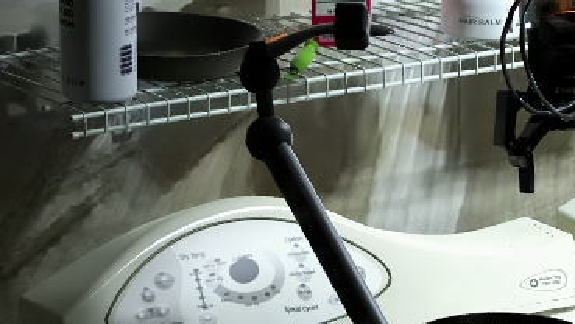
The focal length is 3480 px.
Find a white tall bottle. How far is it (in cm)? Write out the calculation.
Location: (108, 33)
Edges: (59, 34), (135, 32)
Span in pixels = sqrt((135 - 59)^2 + (34 - 32)^2) = 76 px
Real span: about 7.9 cm
Distance = focal length * real span / span in pixels = 3480 * 7.9 / 76 = 361.7 cm
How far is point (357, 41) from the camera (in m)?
2.730
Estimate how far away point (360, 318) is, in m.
2.657
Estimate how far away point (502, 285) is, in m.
3.973
